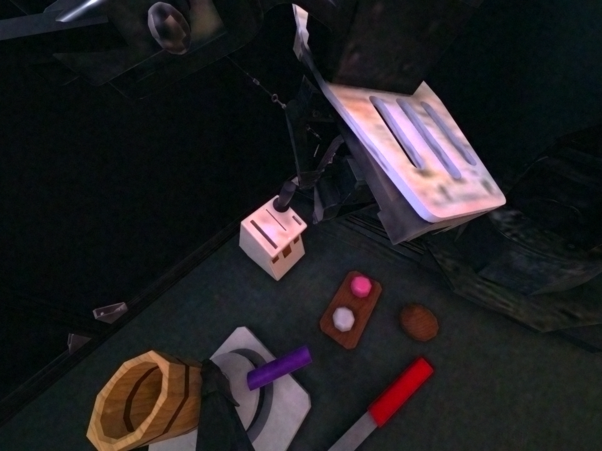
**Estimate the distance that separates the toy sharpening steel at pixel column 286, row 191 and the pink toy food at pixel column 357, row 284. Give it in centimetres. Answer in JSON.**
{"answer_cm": 17.2}

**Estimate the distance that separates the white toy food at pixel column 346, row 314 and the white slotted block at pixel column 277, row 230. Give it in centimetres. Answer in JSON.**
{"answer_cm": 14.7}

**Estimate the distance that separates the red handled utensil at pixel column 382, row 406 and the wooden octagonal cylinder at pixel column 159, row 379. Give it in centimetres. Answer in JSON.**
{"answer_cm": 22.0}

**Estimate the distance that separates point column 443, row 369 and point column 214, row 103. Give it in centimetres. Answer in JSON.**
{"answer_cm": 48.9}

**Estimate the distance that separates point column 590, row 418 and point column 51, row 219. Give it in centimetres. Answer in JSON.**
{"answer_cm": 62.1}

